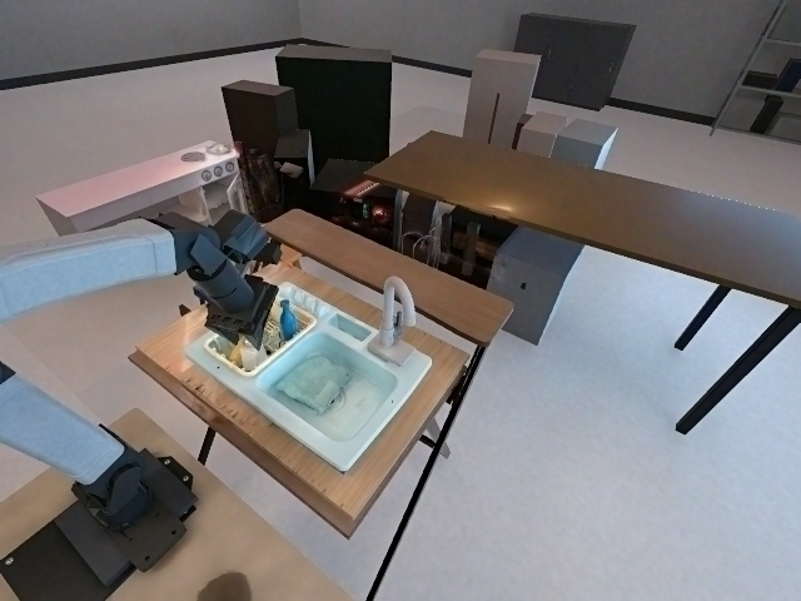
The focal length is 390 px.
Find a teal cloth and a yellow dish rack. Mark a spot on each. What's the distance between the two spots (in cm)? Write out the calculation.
Teal cloth: at (319, 381), depth: about 74.6 cm
Yellow dish rack: at (302, 318), depth: about 80.6 cm
Offset in the image plane: about 12.6 cm
Depth offset = 80.6 - 74.6 = 6.0 cm
Distance = sqrt(offset in the image plane^2 + depth offset^2) = sqrt(12.6^2 + 6.0^2) = 14.0 cm
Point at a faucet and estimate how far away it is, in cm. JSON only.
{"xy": [403, 351], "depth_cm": 73.7}
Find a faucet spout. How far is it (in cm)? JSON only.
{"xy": [384, 339], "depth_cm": 73.2}
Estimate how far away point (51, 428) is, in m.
0.434
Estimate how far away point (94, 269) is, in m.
0.410
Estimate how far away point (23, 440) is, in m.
0.412
